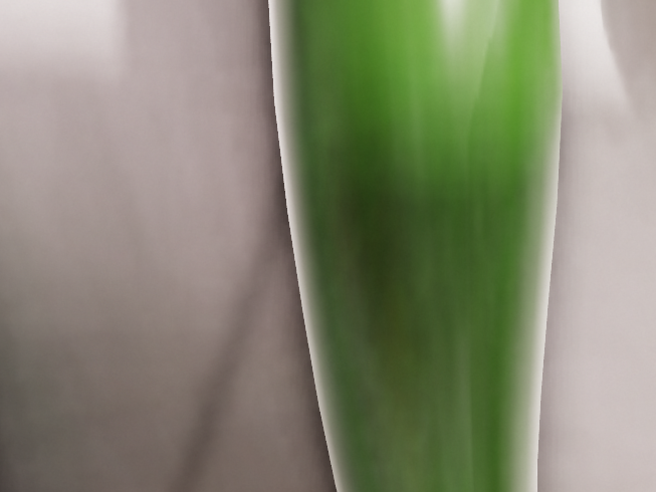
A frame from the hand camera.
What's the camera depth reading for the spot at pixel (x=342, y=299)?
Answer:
Approximately 89 mm.
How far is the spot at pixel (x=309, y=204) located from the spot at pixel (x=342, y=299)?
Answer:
It's about 6 mm.
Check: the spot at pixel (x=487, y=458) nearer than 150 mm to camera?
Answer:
Yes
